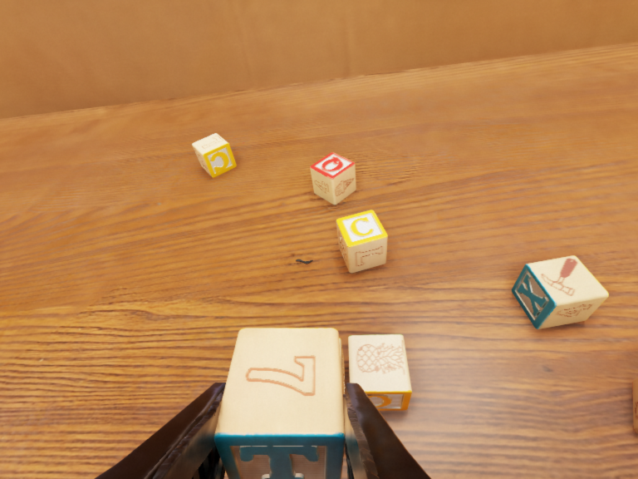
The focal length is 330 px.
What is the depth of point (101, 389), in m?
0.206
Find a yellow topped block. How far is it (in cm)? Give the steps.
Pixel: (355, 230)
Opposite edges: (355, 213), (371, 267)
Apparent span = sqrt((371 - 355)^2 + (267 - 213)^2) = 56 px
Actual span ≈ 4.1 cm
Depth = focal length * actual span / apparent span = 330 * 4.1 / 56 = 24.2 cm
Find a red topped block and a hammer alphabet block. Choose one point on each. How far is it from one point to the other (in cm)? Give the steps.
Red topped block: at (326, 171), depth ≈ 28.4 cm
Hammer alphabet block: at (556, 295), depth ≈ 18.1 cm
Gap in the image plane ≈ 15.2 cm
Depth gap = 28.4 - 18.1 = 10.3 cm
Straight-line distance = sqrt(gap in the image plane^2 + depth gap^2) = sqrt(15.2^2 + 10.3^2) = 18.4 cm
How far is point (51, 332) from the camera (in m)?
0.240
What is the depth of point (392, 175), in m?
0.318
